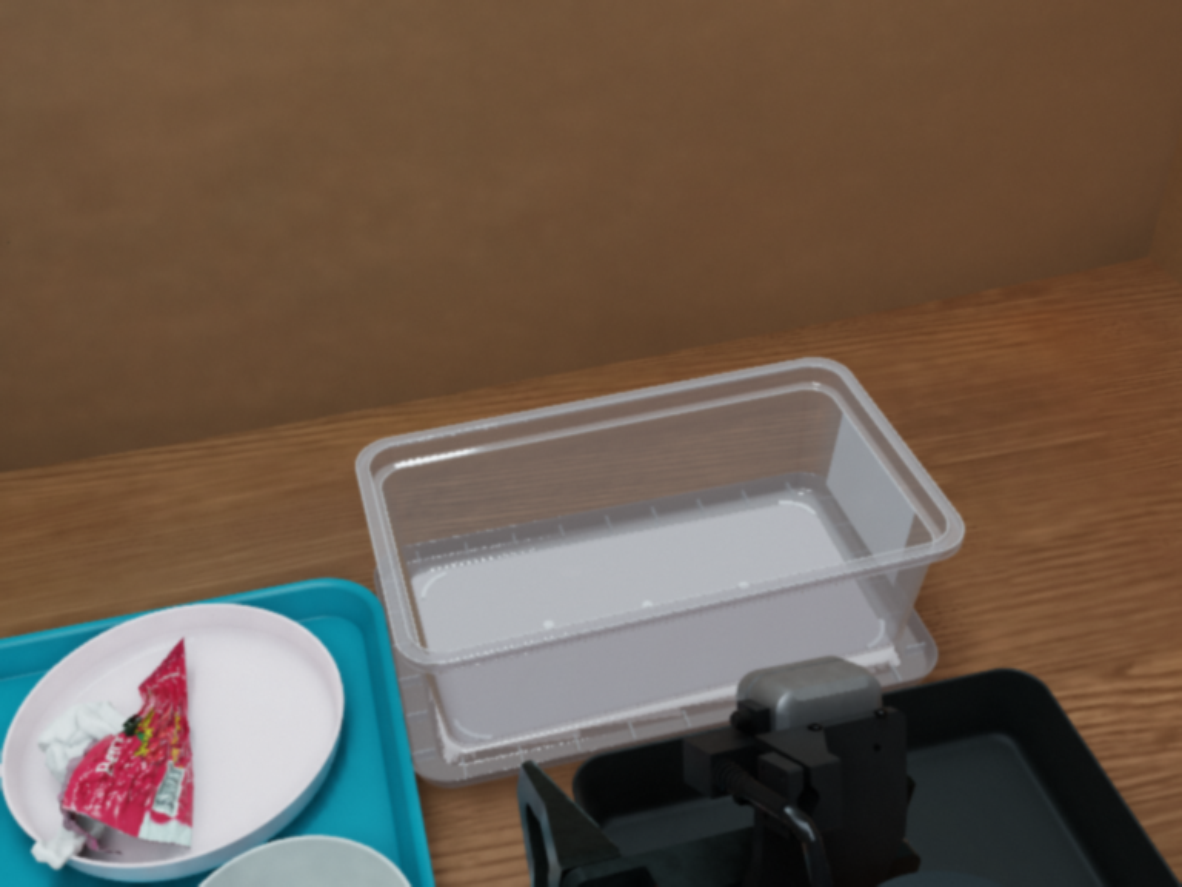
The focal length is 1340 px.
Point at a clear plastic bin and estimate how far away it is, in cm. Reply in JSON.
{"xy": [613, 545], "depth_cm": 86.5}
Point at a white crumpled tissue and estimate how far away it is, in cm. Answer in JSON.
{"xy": [76, 727], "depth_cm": 72.2}
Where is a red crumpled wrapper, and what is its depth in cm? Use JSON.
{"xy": [125, 790], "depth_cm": 68.5}
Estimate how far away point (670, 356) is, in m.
1.05
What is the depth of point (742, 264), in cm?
102.9
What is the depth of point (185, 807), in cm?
71.1
